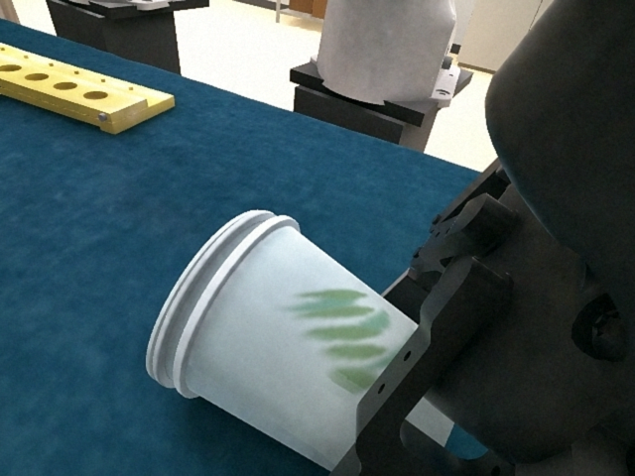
Compute the norm of the vector from the spot at pixel 147,403 to the spot at pixel 456,393. [inches]
Answer: 5.2
Is the yellow block seen at 45,89 out past 9 inches from the camera? True or false?
Answer: true
Would you say the white cup seen at 285,316 lies more than 10 inches from where the camera is? True or false?
Answer: false
